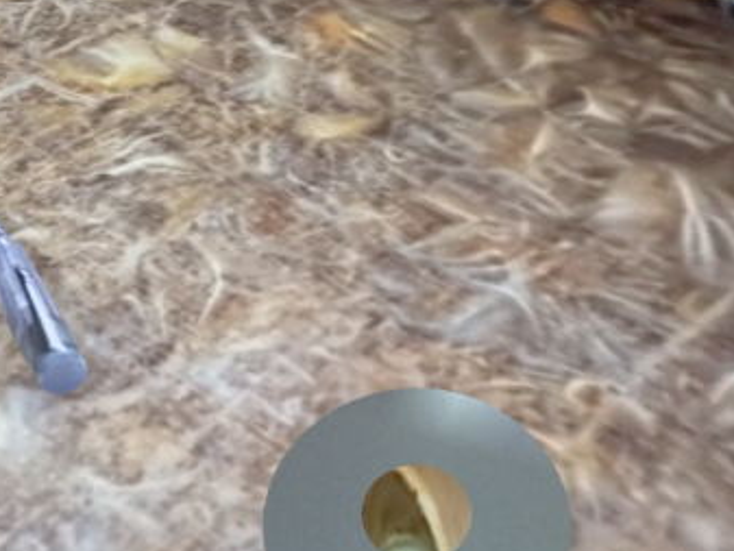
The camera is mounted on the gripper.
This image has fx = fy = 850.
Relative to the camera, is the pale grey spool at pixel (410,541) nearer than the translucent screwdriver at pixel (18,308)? Yes.
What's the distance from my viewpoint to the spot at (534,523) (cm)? 13.8 centimetres.
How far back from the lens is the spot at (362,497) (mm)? 143 millimetres.
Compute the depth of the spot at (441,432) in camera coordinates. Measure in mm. 152 millimetres.
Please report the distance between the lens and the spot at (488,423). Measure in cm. 15.3 centimetres.
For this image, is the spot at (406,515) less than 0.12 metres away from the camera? No.
